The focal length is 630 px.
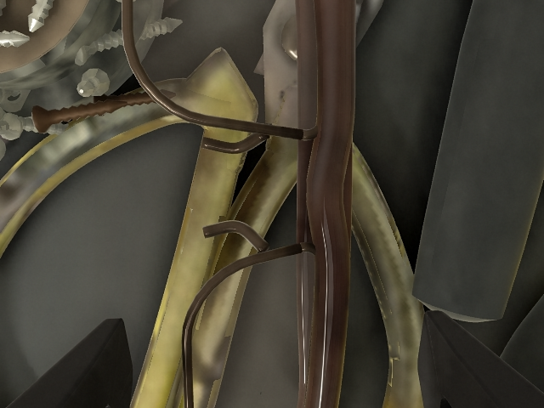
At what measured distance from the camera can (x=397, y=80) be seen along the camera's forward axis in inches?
5.41

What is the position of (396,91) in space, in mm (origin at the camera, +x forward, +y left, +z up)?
(138, -27, 25)

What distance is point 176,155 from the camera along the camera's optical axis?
0.139 metres

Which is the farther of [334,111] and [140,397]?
[140,397]

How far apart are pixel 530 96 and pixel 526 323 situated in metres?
0.047

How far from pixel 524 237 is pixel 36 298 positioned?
105 mm

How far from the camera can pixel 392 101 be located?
13.8 cm

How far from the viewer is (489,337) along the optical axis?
5.65 inches

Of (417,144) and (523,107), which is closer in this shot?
(523,107)

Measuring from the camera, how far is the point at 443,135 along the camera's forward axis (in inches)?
5.09

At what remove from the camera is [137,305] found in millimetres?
142

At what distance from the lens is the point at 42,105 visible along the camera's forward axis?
4.83 inches

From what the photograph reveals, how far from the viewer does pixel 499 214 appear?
12.0 cm

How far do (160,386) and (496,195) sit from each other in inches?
3.11

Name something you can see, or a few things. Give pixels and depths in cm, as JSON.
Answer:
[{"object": "screw", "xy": [21, 39], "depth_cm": 10.4}]

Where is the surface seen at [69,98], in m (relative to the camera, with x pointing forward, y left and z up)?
(0.123, 0.040, 0.021)

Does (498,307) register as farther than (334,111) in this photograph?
Yes
